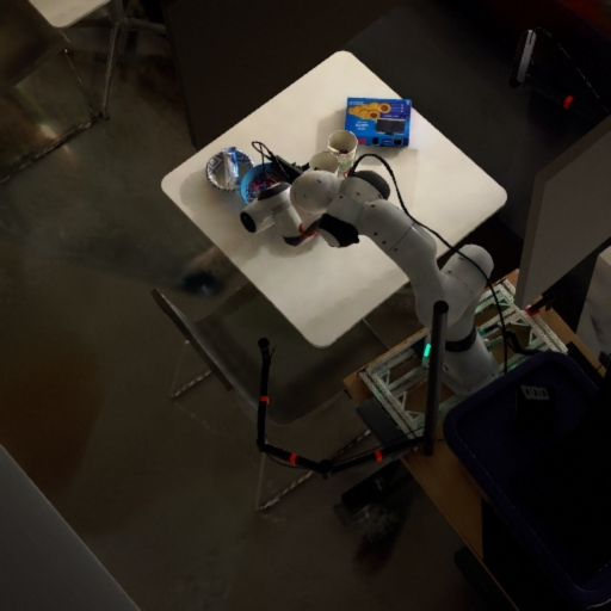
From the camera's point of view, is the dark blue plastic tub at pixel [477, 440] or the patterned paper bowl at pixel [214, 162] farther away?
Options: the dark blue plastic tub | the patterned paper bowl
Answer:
the patterned paper bowl
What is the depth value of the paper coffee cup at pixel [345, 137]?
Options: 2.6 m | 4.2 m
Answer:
4.2 m
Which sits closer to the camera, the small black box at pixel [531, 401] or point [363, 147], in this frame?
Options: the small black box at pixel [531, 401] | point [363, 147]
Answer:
the small black box at pixel [531, 401]
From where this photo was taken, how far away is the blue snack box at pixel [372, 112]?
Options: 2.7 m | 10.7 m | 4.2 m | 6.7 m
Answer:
4.2 m
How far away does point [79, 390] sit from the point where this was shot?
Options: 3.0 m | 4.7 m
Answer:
4.7 m
